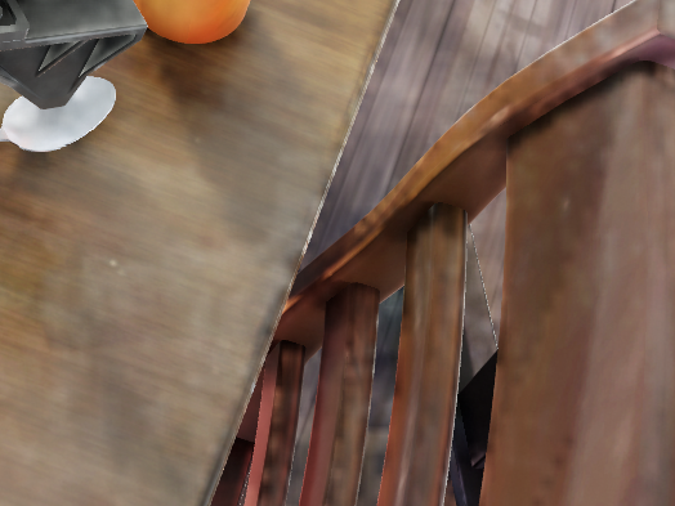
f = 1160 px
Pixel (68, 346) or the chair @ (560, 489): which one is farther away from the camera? Farther: pixel (68, 346)
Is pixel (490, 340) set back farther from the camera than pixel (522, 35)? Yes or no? no
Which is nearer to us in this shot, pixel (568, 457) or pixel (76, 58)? Pixel (568, 457) is closer.
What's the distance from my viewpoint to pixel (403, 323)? Roughly 52.4 cm.
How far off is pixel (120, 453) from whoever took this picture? Estimated at 49.1 cm.
